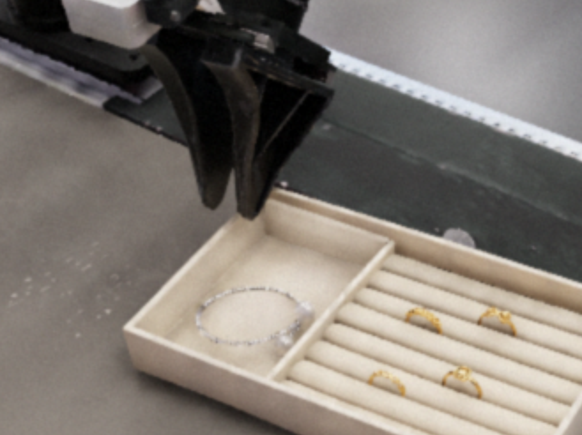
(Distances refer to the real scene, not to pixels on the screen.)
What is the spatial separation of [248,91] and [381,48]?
27.1cm

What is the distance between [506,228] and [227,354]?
0.580 feet

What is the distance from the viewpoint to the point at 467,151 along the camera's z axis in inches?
34.31

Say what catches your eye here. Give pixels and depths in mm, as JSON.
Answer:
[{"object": "silver bracelet", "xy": [303, 308], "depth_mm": 751}]

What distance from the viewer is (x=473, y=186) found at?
0.847 metres

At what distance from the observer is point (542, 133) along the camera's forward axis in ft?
2.895

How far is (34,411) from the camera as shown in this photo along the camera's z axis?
0.742 metres

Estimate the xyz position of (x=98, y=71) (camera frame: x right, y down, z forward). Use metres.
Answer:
(-0.123, -0.093, 0.949)

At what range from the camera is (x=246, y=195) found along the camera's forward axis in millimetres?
774

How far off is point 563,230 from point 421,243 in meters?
0.089

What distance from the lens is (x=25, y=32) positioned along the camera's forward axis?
0.981 m

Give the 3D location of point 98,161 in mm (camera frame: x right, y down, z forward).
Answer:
(-117, -34, 904)

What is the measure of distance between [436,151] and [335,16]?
0.572 feet

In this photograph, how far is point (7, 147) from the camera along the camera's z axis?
92.5 cm

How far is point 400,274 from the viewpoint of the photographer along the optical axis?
77.4 cm
